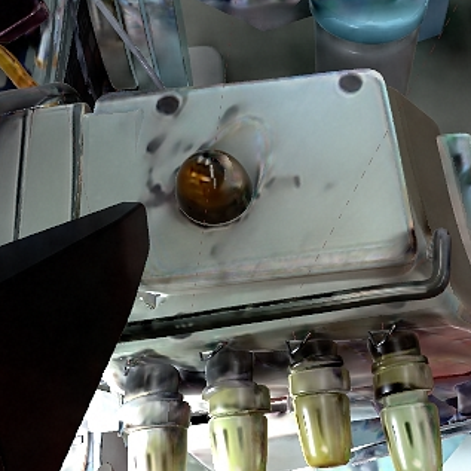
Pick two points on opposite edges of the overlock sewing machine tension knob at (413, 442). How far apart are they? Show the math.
Physical size ≈ 1.8 cm
Endpoints: (387, 447), (441, 438)
Size in the image = √((441 − 387)² + (447 − 438)²) = 55 px
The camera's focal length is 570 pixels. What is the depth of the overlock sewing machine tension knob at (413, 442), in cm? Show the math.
Distance from the camera = focal length × physical size ÷ size in the image = 570 × 1.8 ÷ 55 = 18.7 cm
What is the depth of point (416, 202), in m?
0.208
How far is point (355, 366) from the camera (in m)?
0.218
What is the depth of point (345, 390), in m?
0.194
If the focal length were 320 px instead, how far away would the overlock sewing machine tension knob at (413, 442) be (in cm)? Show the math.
Distance from the camera = focal length × physical size ÷ size in the image = 320 × 1.8 ÷ 55 = 10.5 cm
